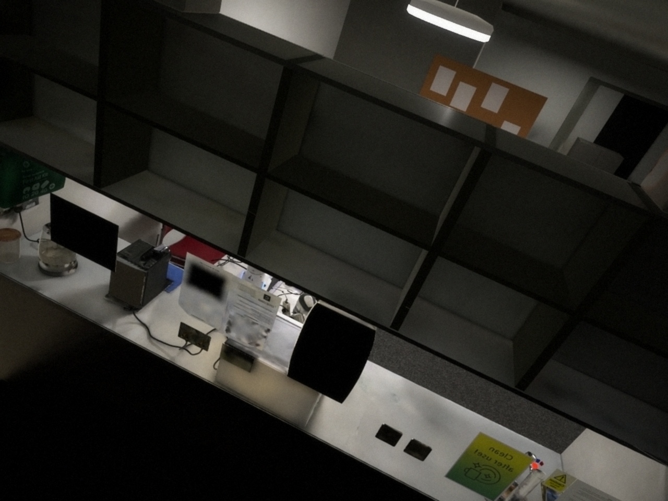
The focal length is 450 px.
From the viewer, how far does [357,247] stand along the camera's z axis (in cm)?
175.8

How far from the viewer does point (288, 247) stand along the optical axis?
176.0 cm

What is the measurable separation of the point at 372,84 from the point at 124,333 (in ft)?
4.972

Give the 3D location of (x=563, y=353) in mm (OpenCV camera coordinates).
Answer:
(857, 384, 1695)

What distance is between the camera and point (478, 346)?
1.622 metres

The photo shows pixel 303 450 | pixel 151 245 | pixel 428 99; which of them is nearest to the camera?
pixel 428 99

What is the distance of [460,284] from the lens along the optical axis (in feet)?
5.541

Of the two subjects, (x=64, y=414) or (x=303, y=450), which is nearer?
(x=303, y=450)

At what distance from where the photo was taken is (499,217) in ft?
5.049

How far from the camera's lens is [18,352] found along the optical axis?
232.7cm

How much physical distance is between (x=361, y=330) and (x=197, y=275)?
2.147 ft

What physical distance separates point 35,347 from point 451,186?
7.001 ft

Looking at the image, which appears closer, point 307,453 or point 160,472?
point 307,453

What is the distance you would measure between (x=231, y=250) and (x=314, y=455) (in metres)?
0.982

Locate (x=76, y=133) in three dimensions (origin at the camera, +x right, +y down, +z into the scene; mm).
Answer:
(-1119, -510, 1979)

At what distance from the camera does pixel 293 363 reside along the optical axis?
5.757 feet

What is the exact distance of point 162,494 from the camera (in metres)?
2.383
